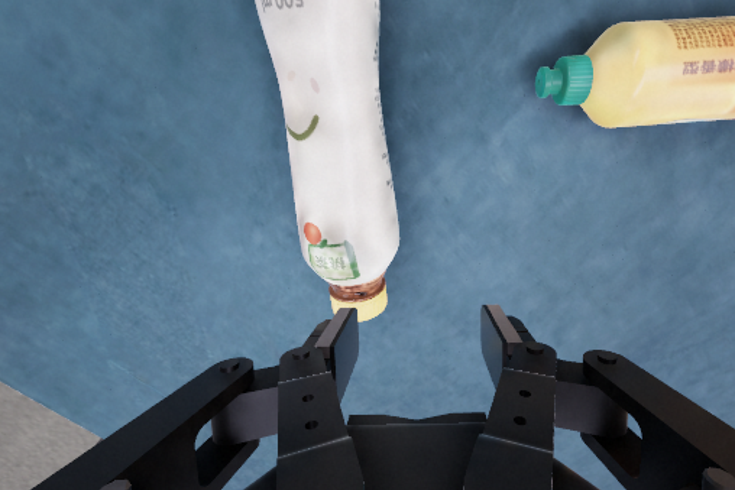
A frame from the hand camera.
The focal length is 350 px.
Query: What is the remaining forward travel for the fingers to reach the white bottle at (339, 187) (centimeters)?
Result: 6.0 cm.
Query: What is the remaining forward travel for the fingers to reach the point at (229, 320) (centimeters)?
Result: 15.4 cm.
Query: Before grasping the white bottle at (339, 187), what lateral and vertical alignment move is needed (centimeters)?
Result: 4.5 cm to the left, 5.8 cm up.
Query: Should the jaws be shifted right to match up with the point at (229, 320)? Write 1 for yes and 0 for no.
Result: 0
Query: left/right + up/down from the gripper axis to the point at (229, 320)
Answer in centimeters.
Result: 16.6 cm to the left, 6.0 cm down.
